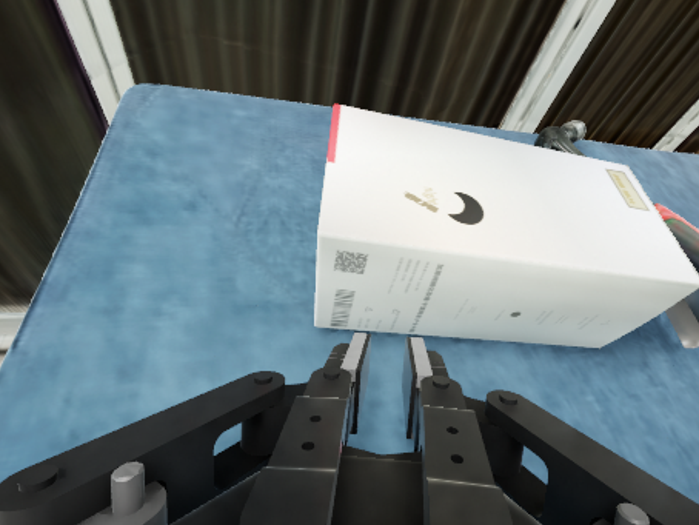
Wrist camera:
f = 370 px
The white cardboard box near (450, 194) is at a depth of 7 inches.
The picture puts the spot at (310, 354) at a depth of 8 inches.
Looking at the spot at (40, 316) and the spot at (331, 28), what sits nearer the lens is the spot at (40, 316).
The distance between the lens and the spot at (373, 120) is 8 inches.
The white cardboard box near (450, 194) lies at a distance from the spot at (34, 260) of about 28 inches.
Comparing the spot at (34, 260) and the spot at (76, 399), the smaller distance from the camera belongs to the spot at (76, 399).
